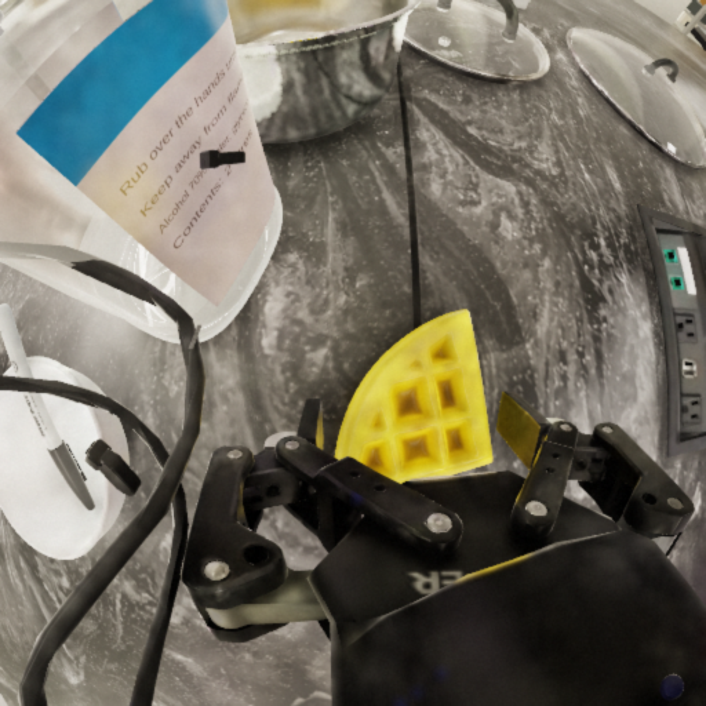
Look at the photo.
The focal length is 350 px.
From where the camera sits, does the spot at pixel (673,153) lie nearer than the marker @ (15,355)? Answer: No.
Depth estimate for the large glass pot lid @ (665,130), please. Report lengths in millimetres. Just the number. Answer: 219
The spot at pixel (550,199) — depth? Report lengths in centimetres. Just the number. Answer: 21.8
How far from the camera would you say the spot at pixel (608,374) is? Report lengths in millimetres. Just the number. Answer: 202
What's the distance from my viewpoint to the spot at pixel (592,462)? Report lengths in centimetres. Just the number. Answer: 11.2
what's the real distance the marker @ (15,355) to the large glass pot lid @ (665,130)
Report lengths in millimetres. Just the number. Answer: 580
